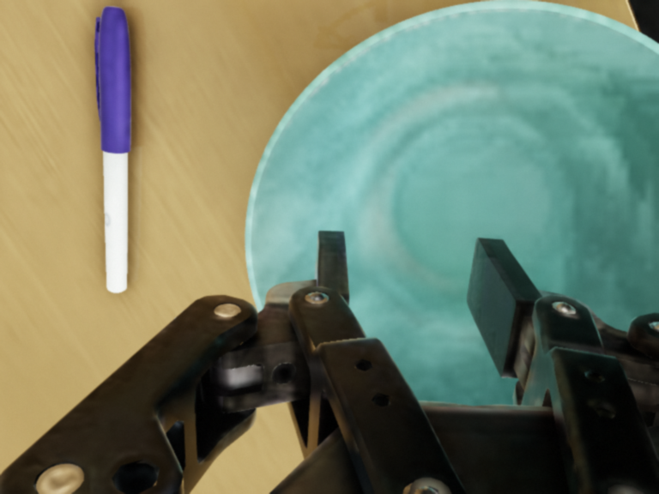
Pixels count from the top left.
**Question:** I want to know how far pixel x=4, y=368 is from the camera. In inches, please.
**Answer:** Around 14.1 in

**Question:** Quick one: pixel x=457, y=330 or pixel x=639, y=212, which is farther out from the camera?
**Answer:** Pixel x=457, y=330

**Question:** Where along the depth axis is pixel x=388, y=375, counting from the camera in inches?
**Answer:** Around 3.8 in

**Question:** What depth would a depth sensor at the camera report for pixel x=524, y=53 in inches?
**Answer:** Around 9.0 in

**Question:** Depth estimate for pixel x=535, y=409, please. In inches, please.
**Answer:** Around 4.1 in

**Question:** What is the true 3D distance from pixel x=4, y=368 to pixel x=639, y=212 in inches?
**Answer:** Around 13.7 in

**Question:** Now find how far pixel x=524, y=53 is from pixel x=527, y=361. In inches, please.
**Answer:** Around 5.5 in

**Question:** Need depth of pixel x=527, y=361 from the camera. In inches, please.
**Answer:** Around 5.4 in

